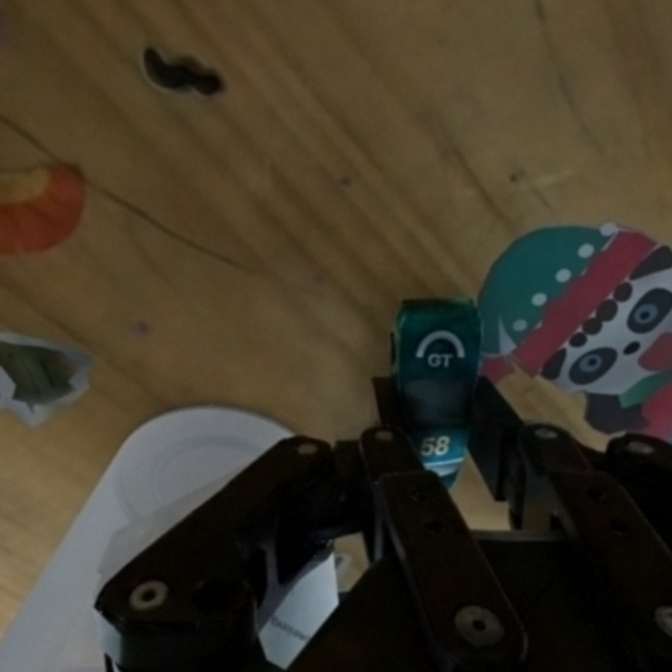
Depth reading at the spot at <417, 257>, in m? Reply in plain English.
It's roughly 0.163 m from the lens.

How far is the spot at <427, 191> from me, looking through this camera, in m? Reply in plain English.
0.152 m, roughly.

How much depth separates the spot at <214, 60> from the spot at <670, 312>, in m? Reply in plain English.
I'd say 0.042 m.

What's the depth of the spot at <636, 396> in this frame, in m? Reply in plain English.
The spot at <636, 396> sits about 0.192 m away.

